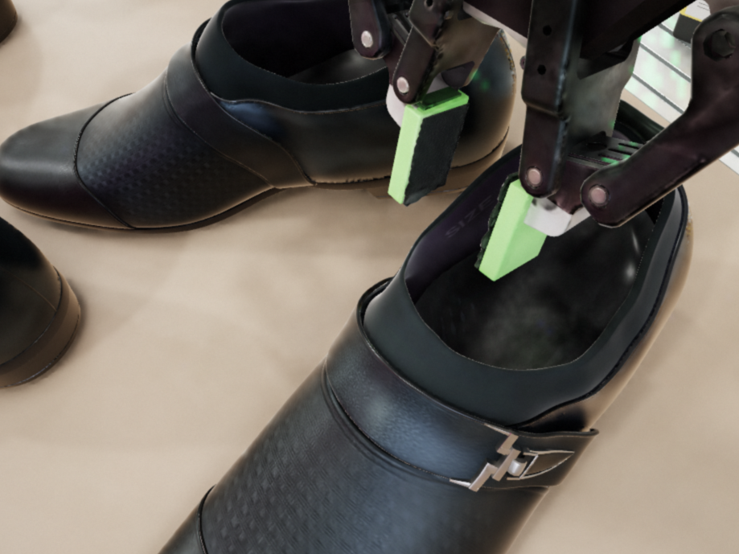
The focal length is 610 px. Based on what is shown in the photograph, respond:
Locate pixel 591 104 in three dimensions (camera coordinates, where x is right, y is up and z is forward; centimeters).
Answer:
(5.5, 4.3, 15.1)

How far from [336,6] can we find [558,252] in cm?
15.2

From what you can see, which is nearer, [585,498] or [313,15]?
[585,498]

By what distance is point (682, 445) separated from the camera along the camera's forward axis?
241 millimetres

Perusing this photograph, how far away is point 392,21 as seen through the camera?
186 millimetres

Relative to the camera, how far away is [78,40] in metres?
0.41

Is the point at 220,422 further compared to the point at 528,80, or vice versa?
the point at 220,422

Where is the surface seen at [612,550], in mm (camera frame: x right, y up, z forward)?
(90, -102, 226)

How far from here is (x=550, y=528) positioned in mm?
233

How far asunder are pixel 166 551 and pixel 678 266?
20.0 cm

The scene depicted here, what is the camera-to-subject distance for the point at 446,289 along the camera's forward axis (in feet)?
0.76

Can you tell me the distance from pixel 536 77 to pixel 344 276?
171 millimetres

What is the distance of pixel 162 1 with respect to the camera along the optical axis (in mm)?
425

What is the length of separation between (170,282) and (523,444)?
0.663 ft

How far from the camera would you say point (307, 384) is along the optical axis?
0.662 ft

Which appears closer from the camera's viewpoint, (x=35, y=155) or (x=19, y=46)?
(x=35, y=155)

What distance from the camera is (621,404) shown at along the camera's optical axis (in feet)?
0.83

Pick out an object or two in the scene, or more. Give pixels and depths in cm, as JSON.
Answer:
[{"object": "black shoe", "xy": [133, 166], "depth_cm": 28.2}]
